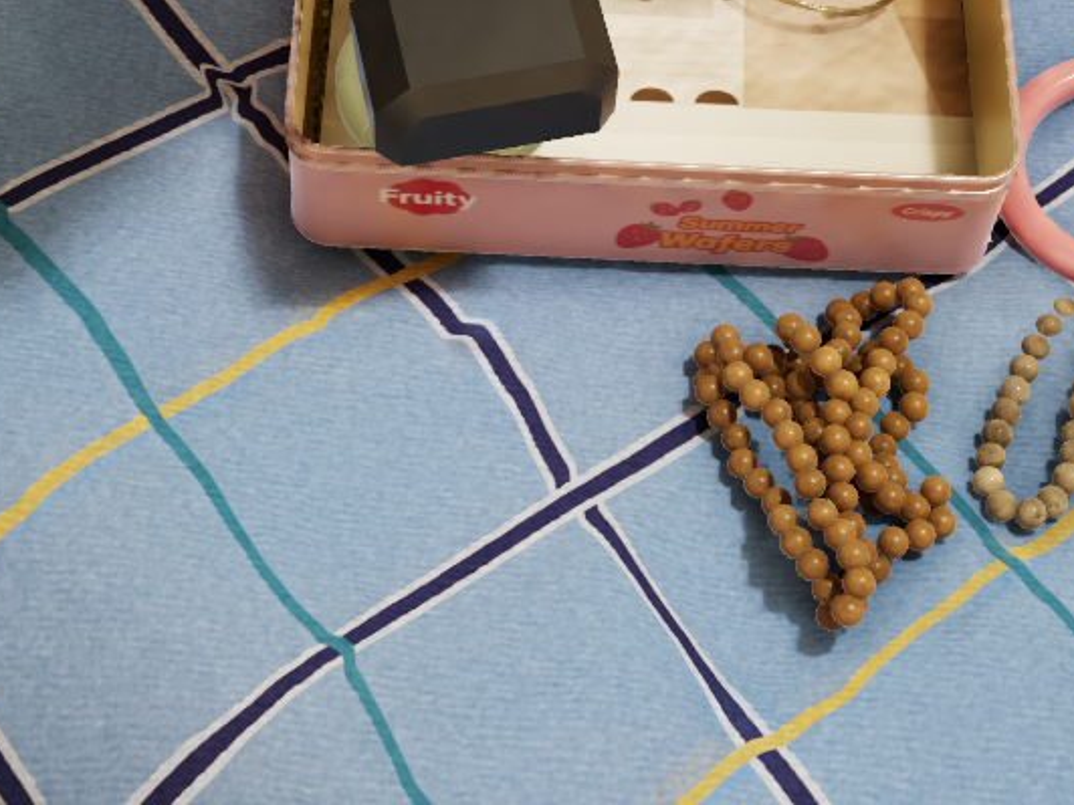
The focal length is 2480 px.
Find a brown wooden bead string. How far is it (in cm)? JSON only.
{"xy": [842, 430], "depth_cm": 64.6}
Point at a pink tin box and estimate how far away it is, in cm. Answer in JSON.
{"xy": [578, 216], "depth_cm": 68.3}
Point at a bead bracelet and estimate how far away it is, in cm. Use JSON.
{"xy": [1064, 307], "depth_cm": 69.4}
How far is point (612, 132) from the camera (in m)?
0.721
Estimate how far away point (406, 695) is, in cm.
62.2
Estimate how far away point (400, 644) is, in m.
0.628
